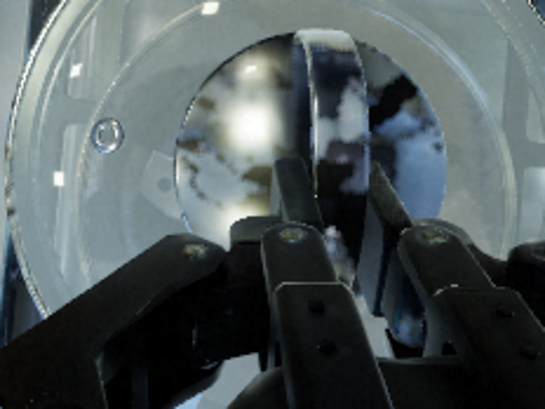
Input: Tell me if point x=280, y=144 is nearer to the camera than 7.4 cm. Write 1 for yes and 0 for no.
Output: 0
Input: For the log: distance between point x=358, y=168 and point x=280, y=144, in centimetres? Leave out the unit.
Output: 3.5
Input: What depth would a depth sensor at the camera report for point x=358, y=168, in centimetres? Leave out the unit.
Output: 15.1
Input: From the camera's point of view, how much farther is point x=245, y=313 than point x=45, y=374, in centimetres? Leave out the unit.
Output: 3.3
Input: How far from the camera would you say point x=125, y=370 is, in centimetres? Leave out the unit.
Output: 10.6
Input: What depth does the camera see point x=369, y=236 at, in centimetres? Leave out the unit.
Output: 15.0
